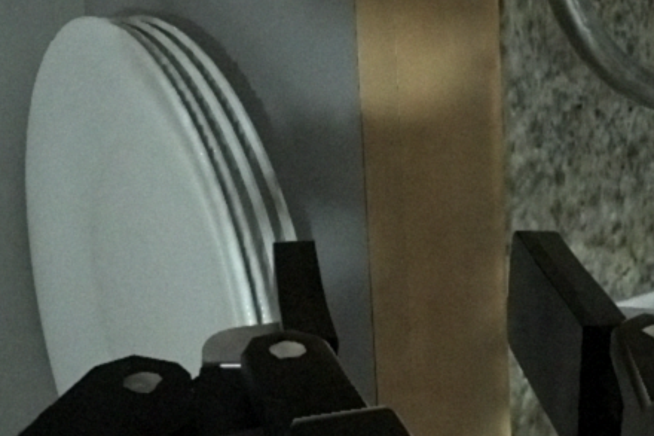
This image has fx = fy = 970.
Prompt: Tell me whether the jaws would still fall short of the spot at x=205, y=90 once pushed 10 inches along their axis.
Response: nope

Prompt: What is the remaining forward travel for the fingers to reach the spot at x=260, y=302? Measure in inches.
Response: 5.8 inches

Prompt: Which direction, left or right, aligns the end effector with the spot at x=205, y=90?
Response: left

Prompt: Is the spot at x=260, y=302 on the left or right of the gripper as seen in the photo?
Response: left

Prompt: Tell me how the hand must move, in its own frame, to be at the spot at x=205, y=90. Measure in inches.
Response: 1.5 inches left / 0.4 inches down / 7.9 inches forward

